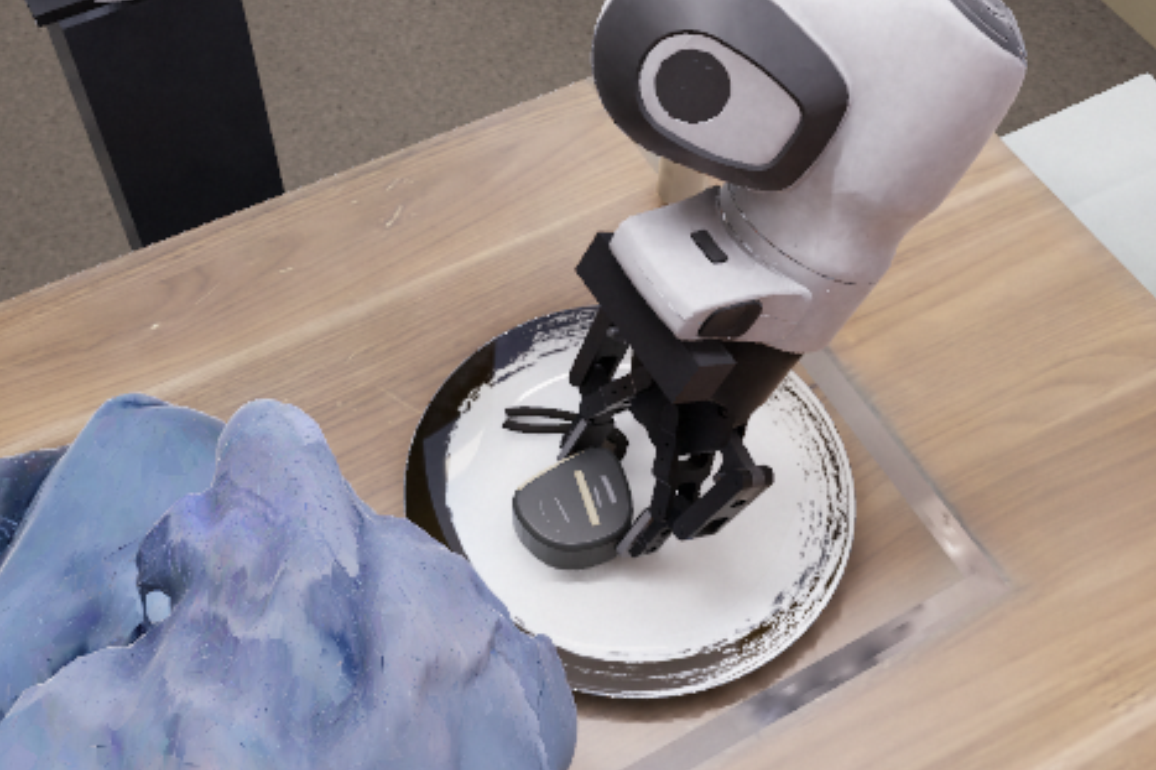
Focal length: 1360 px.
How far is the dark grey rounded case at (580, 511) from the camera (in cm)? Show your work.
True size ≈ 7.0 cm
Endpoints: (522, 546), (628, 484)
Apparent size = √((628 - 522)² + (546 - 484)²) = 123 px
Distance from the camera = focal length × true size / apparent size = 1360 × 7.0 / 123 = 77.4 cm
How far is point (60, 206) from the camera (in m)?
2.073
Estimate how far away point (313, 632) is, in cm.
56.6
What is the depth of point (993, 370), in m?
0.853
